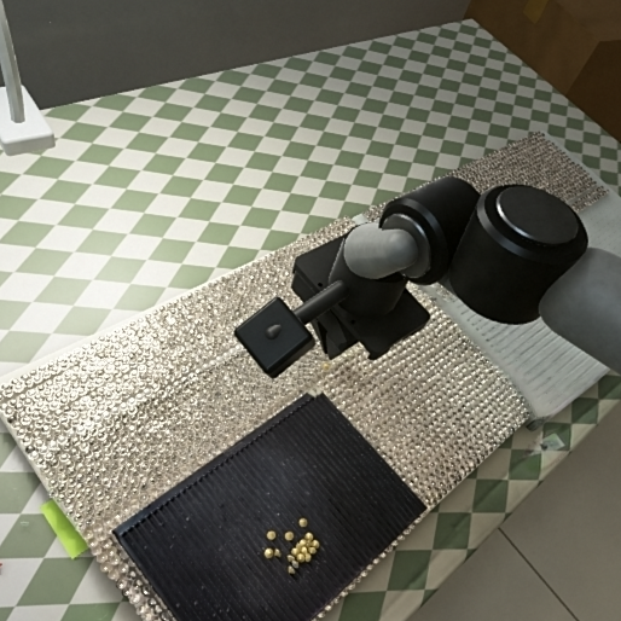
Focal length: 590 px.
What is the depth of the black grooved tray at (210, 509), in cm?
44.4
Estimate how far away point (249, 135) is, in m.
0.736
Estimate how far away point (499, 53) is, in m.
1.045
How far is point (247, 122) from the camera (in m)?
0.748
